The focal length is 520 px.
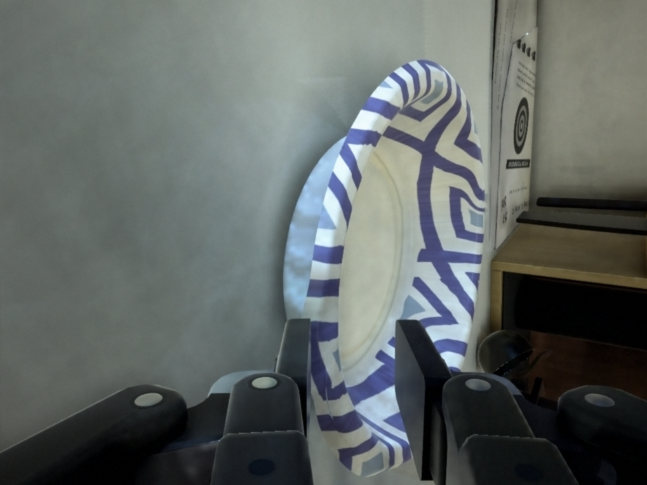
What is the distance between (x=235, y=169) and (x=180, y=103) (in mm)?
27

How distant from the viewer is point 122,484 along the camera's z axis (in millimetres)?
81

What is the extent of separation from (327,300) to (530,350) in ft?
1.018

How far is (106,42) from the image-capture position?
11.5 centimetres

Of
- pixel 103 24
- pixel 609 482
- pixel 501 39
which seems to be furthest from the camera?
pixel 501 39

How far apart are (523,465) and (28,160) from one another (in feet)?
0.335

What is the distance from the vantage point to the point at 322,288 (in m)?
0.135

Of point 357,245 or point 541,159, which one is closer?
point 357,245

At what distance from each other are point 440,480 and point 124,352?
0.080 metres

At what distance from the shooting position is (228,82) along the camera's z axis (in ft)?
0.483

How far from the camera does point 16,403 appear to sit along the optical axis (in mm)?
107

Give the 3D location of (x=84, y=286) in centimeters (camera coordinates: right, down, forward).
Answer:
(-5.4, 1.0, 11.7)

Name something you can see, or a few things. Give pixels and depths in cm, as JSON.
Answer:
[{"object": "leaflet", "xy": [510, 30], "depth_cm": 37.8}, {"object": "black coffee scoop", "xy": [503, 355], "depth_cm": 37.6}, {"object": "black kitchen utensil", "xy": [611, 223], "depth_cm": 37.3}, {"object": "paper instruction booklet", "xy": [506, 210], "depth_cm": 42.1}]

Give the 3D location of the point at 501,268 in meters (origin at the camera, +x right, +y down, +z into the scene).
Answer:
(0.139, 0.020, 0.401)

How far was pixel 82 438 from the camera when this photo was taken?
73mm

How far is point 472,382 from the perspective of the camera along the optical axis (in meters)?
0.090

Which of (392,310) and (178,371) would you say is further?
(392,310)

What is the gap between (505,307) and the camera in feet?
1.384
